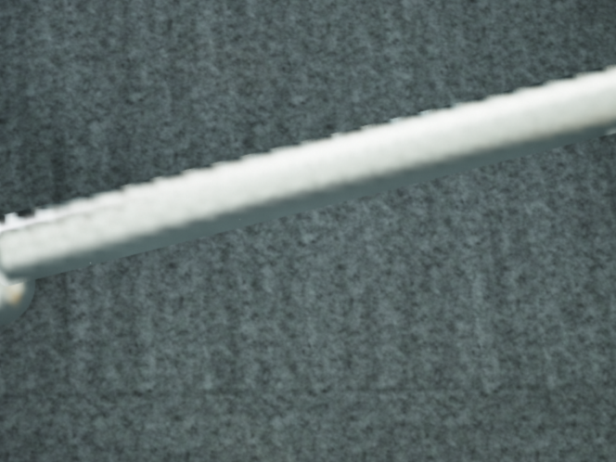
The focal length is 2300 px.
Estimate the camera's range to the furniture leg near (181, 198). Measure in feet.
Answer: 5.1 ft.
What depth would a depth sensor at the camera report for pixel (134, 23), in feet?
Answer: 5.8 ft.
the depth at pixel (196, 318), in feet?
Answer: 5.4 ft.
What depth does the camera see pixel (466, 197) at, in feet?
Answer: 5.7 ft.
